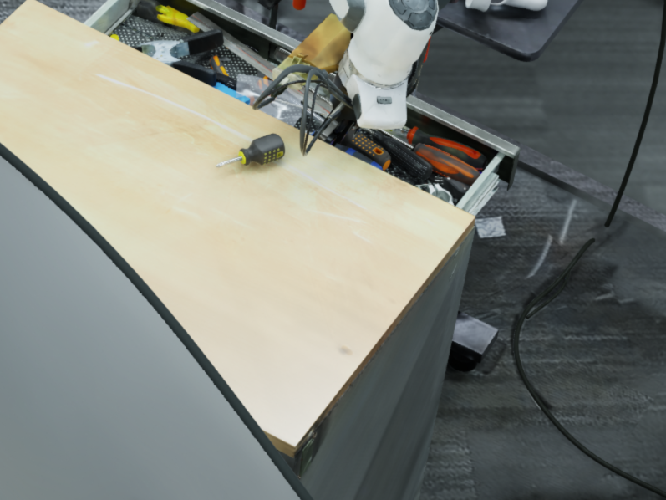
Compare the depth of point (603,135) and the metal ruler at (240,47). Which is farther? Point (603,135).
Give me the range from the camera to point (539,301). 4.24 meters.
Point (572,51): more than 2 meters from the lens or not? (yes/no) Yes.
What distance is point (191,457) from the camera at? 2.40 meters.
Is distance camera to point (426,86) smaller than 3 meters? (yes/no) No.
Give me the range from the camera to point (176,90). 3.26 meters.
